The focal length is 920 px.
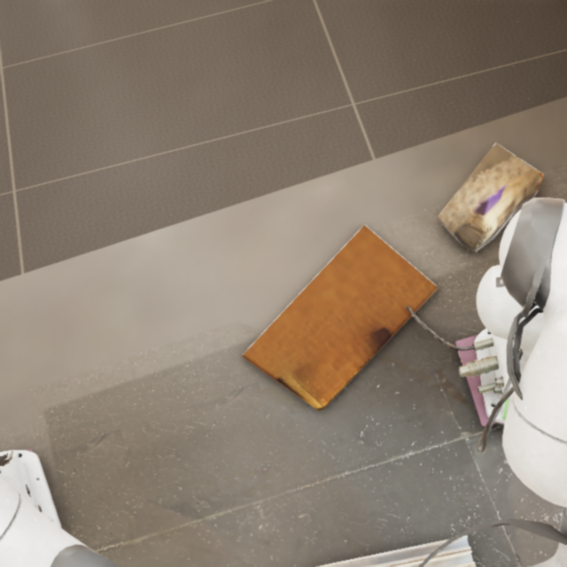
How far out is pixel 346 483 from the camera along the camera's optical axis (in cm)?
149.5

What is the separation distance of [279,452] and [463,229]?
0.529 m

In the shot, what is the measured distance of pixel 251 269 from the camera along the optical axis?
172.5 cm

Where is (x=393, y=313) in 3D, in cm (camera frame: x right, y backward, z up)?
(19.5, -162.8, -5.3)

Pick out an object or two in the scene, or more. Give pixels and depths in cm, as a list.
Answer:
- orange-brown rectangular board [362,271]: 167.7 cm

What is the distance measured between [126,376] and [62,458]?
0.177 metres

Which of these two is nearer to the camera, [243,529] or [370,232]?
[243,529]

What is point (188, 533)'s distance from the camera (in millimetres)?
1481

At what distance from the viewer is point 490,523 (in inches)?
39.65

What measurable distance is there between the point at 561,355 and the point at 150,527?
2.892 feet

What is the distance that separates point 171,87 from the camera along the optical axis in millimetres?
1985

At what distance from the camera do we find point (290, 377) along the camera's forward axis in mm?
1587

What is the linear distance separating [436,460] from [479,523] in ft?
0.395

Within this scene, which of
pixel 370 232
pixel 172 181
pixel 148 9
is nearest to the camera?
pixel 370 232

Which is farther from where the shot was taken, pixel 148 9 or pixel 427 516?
pixel 148 9

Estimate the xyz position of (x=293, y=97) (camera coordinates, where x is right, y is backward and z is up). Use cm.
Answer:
(2.1, -193.3, 39.2)

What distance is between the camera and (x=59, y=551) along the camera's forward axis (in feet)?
2.775

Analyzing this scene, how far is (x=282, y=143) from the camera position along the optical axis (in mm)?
1872
